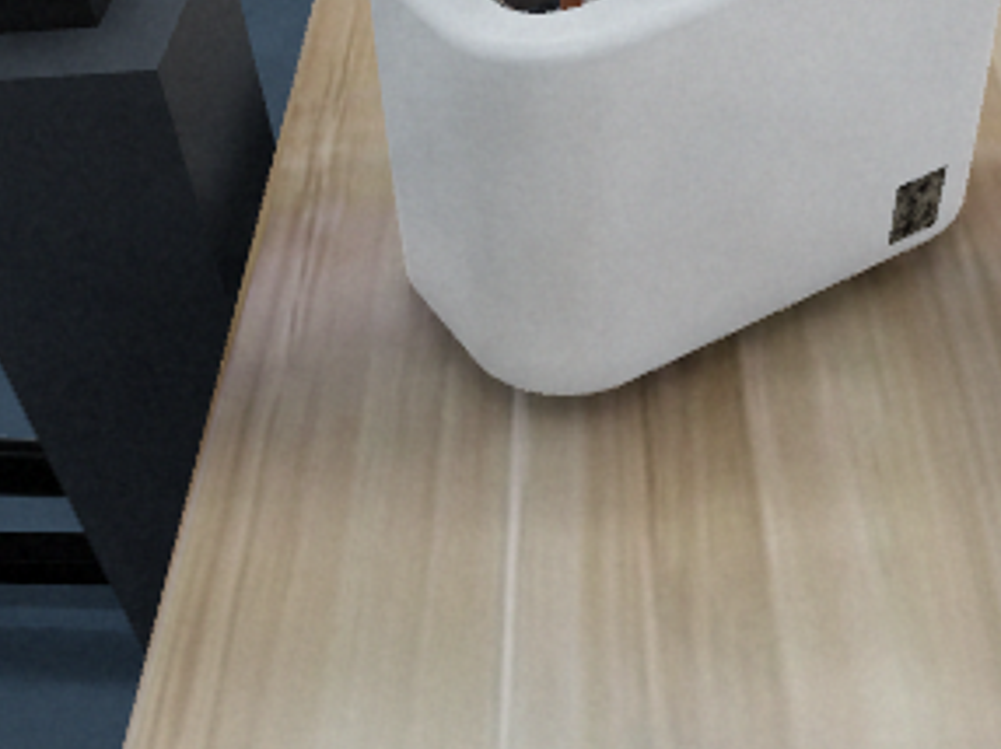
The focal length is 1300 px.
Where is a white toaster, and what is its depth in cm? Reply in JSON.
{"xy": [635, 155], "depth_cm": 41.9}
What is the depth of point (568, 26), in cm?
39.2
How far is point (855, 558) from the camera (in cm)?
43.0
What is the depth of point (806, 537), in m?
0.438
